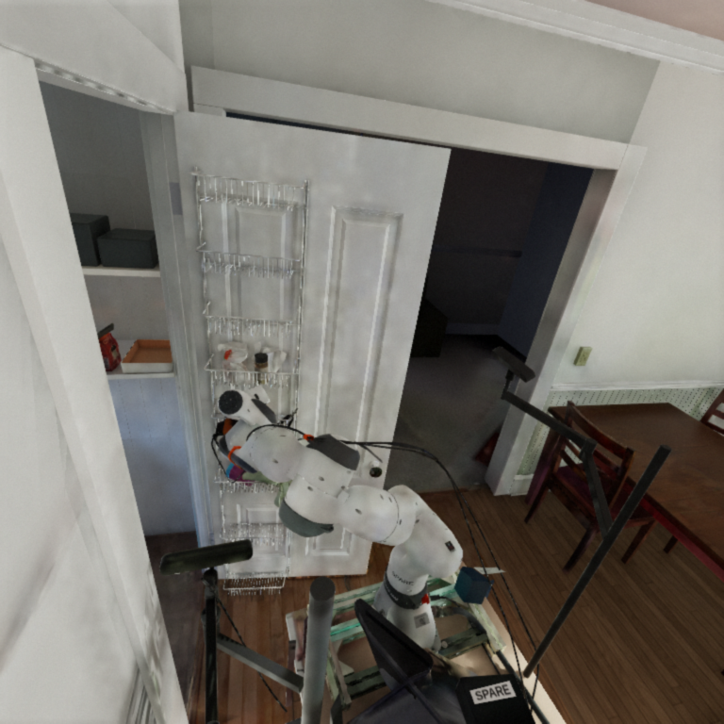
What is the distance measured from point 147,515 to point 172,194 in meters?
1.727

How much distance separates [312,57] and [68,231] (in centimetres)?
127.5

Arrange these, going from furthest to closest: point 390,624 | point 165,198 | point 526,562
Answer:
point 526,562
point 165,198
point 390,624

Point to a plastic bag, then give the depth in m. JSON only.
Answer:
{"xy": [238, 356], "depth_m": 1.269}

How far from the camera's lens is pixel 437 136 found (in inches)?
60.05

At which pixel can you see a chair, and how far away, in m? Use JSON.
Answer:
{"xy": [575, 494], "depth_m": 2.202}

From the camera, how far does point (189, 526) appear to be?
2175 mm

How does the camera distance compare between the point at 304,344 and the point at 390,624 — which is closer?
the point at 390,624

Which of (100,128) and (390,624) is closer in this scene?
(390,624)

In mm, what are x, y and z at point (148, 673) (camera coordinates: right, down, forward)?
(-415, 606, 743)

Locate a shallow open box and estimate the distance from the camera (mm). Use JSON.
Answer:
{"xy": [154, 352], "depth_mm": 1521}

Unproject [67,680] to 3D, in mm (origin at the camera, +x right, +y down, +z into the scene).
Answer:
(-361, 390, 468)

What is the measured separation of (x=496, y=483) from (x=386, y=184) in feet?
7.458

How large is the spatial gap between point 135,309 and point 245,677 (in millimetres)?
1610

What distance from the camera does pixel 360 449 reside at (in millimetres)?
1642

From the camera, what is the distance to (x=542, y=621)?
1.976 m

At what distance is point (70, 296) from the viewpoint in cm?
44.9

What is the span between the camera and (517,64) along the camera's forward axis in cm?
148.3

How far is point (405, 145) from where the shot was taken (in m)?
1.097

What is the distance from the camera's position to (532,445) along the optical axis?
101.46 inches
